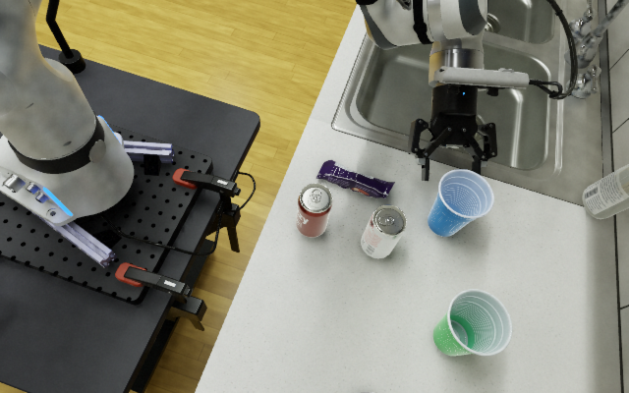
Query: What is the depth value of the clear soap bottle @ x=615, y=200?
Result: 76.5cm
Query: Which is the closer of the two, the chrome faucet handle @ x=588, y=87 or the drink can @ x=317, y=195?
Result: the drink can
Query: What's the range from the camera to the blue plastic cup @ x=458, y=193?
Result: 76.2cm
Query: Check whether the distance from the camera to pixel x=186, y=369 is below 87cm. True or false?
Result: false
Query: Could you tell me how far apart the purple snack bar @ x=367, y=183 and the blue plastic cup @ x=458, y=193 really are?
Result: 16.2cm
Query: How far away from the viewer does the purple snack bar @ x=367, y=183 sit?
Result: 79.2cm
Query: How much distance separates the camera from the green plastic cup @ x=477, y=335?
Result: 66.8cm
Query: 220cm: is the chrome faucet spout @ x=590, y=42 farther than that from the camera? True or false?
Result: false
